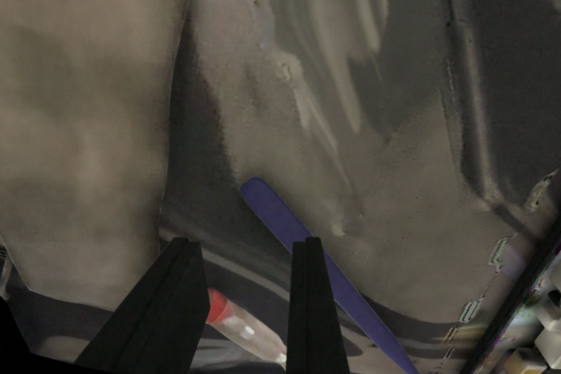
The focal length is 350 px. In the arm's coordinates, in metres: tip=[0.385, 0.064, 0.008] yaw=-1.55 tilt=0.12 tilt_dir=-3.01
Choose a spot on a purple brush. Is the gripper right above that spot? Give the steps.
Purple brush: pixel (356, 306)
Going straight down, the gripper lands at: (263, 192)
Gap right in the image ~ 0.040 m
Gap up in the image ~ -0.057 m
Image right, in the arm's axes = (cos(yaw), sin(yaw)) = (cos(-1.55), sin(-1.55)) = (0.021, -1.000)
Image up, in the arm's axes = (-sin(yaw), cos(yaw)) = (1.000, 0.021)
Move = gap right * image right + gap up * image up = 0.040 * (0.021, -1.000) + (-0.057) * (1.000, 0.021) = (-0.056, -0.041) m
Target = tip + move = (0.385, 0.064) + (-0.056, -0.041) = (0.329, 0.023) m
Distance to move = sqrt((-0.056)**2 + (-0.041)**2) = 0.069 m
Lined up (within 0.02 m)? 0.069 >= 0.02, so no
